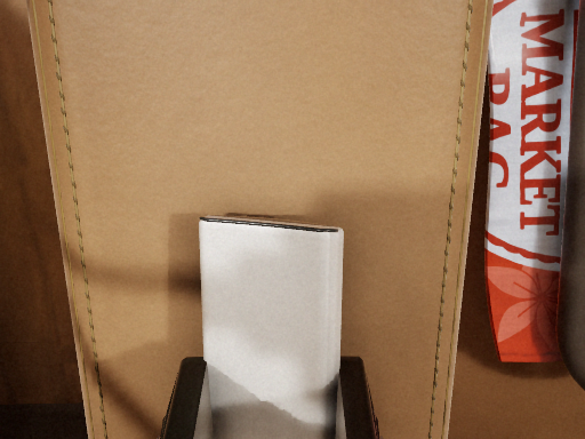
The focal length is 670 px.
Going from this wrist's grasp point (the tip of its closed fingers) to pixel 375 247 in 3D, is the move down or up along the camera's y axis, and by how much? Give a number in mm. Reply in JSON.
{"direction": "up", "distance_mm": 34}

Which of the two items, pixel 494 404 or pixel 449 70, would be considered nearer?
pixel 449 70

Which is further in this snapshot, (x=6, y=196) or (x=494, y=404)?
(x=6, y=196)

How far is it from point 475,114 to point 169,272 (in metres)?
0.081

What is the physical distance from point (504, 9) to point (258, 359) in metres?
0.262

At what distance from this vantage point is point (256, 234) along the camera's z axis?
0.140m

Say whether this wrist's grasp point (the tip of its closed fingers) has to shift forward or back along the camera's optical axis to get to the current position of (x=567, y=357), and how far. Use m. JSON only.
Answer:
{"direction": "forward", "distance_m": 0.210}

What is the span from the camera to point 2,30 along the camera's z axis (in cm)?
82.1

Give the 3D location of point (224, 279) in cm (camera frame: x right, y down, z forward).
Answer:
(-1.5, 1.3, 14.4)

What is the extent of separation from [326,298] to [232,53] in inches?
2.18

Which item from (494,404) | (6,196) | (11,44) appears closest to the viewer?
(494,404)

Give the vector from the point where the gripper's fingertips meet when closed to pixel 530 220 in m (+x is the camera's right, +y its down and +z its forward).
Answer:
(0.135, -0.040, 0.205)

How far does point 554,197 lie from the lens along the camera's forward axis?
1.167ft

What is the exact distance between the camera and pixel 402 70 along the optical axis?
14.4 centimetres

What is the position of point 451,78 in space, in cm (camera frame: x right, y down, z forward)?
(3.5, -3.1, 14.5)

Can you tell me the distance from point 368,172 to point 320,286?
3.0cm

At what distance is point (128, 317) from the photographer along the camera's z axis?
0.166 metres

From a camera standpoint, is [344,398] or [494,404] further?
[494,404]

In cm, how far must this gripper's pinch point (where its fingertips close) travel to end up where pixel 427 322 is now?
4.2

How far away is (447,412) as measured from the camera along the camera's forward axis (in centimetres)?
18.6

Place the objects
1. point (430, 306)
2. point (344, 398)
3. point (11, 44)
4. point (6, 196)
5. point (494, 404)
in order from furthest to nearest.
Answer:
point (6, 196), point (11, 44), point (494, 404), point (430, 306), point (344, 398)

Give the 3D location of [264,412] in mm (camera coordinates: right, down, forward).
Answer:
(-6, 44, 152)

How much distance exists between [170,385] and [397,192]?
7.7cm

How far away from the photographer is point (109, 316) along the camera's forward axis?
0.167 metres

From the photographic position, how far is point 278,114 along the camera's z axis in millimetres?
146

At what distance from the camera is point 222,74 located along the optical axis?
143 millimetres

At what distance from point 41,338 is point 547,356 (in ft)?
2.603
